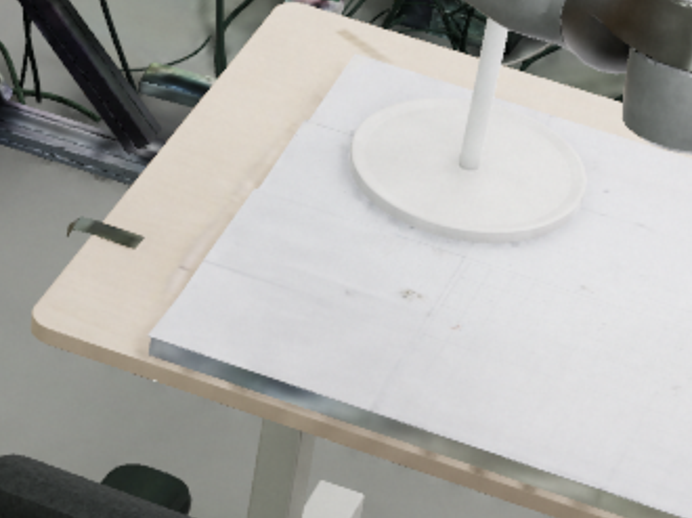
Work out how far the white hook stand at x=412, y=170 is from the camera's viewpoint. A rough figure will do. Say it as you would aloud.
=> Three hundred twenty-four centimetres
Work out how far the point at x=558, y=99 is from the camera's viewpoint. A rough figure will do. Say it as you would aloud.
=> Three hundred forty-two centimetres
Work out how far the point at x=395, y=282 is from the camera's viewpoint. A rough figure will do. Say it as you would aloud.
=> Three hundred eleven centimetres
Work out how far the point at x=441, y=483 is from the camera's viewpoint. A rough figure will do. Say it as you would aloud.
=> Three hundred ninety-two centimetres
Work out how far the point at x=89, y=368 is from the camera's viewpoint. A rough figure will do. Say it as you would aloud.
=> Four hundred centimetres
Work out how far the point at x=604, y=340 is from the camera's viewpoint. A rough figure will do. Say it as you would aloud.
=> Three hundred nine centimetres
